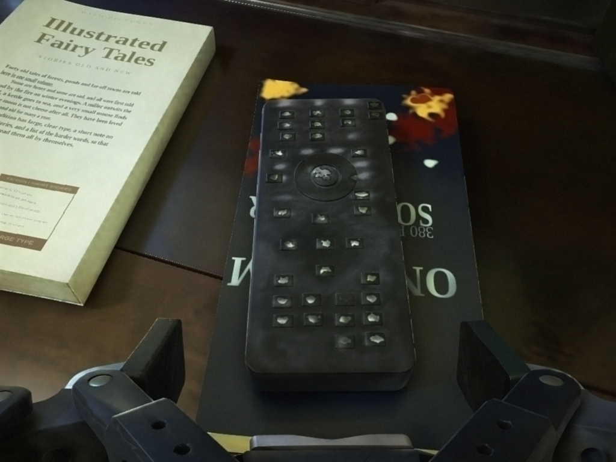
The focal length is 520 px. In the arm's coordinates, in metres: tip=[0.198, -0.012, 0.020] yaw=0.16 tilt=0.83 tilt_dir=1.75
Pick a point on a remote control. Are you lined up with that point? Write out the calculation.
Remote control: at (296, 317)
Where the gripper would land if lowered vertically: (320, 340)
Gap right in the image ~ -0.008 m
Gap up in the image ~ 0.008 m
Image right, in the arm's axes = (cos(yaw), sin(yaw)) = (cos(0.16), sin(0.16)) = (0.987, 0.159)
Image up, in the arm's axes = (-sin(yaw), cos(yaw)) = (-0.159, 0.987)
Move = gap right * image right + gap up * image up = -0.008 * (0.987, 0.159) + 0.008 * (-0.159, 0.987) = (-0.009, 0.007) m
Goal = tip + move = (0.198, -0.012) + (-0.009, 0.007) = (0.189, -0.005) m
Length of the move = sqrt((-0.009)**2 + 0.007**2) = 0.011 m
Lined up (within 0.02 m)? 0.011 < 0.02, so yes
